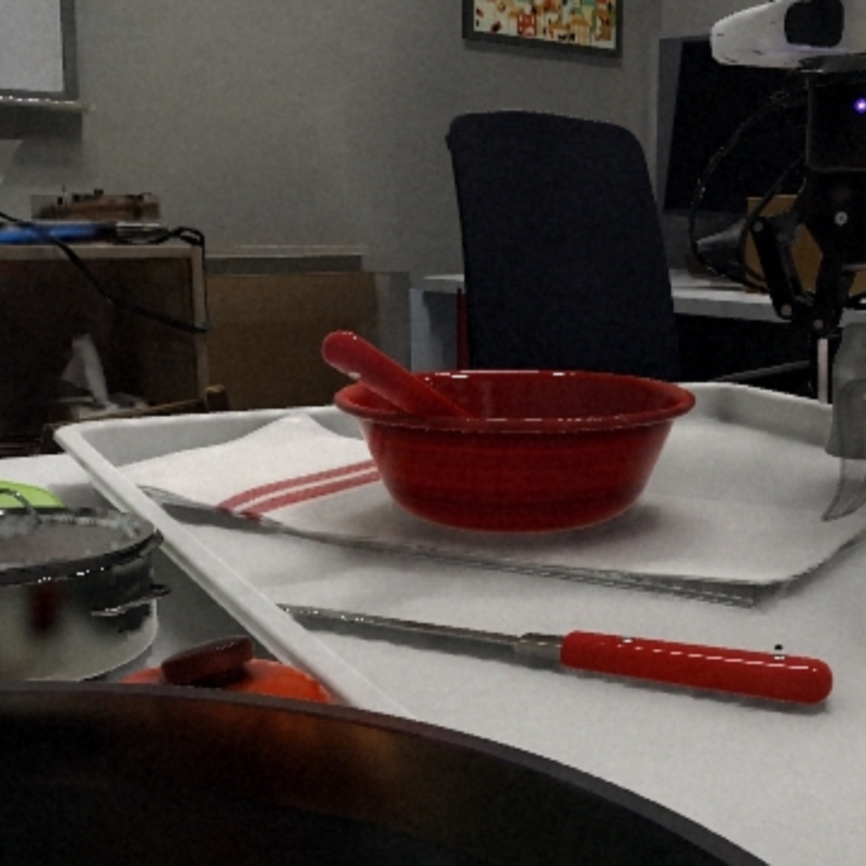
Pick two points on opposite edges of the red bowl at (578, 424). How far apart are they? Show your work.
Physical size ≈ 12.7 cm
Edges: (371, 452), (660, 452)
Size in the image = 660 - 371 = 289 px
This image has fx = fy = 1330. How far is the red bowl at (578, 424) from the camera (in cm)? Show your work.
Depth = focal length · physical size / size in the image = 1330 · 12.7 / 289 = 58.4 cm
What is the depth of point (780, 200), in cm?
225.7
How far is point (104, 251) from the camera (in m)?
2.023
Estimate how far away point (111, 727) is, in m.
0.253
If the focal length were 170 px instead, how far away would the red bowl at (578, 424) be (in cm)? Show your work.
Depth = focal length · physical size / size in the image = 170 · 12.7 / 289 = 7.5 cm
